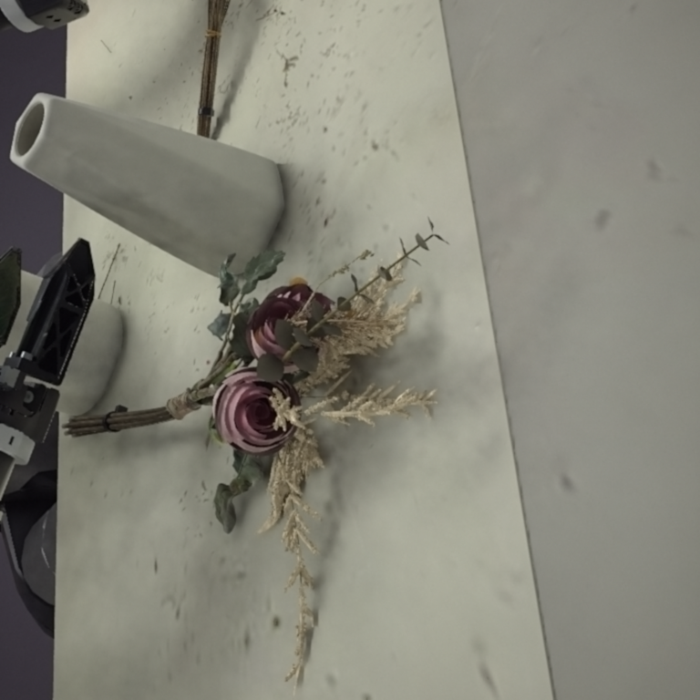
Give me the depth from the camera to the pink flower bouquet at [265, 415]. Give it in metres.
Approximately 0.81 meters

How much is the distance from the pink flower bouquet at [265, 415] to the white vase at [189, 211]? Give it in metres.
Approximately 0.16 meters

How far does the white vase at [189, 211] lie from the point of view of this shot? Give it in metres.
Approximately 0.91 meters

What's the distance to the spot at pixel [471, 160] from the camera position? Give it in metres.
Approximately 0.81 meters

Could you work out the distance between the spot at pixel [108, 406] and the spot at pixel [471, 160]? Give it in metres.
Approximately 0.33 meters

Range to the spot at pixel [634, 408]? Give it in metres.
Approximately 0.67 meters

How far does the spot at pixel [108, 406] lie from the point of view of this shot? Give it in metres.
Approximately 1.04 meters

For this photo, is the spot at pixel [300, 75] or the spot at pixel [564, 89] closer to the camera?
The spot at pixel [564, 89]

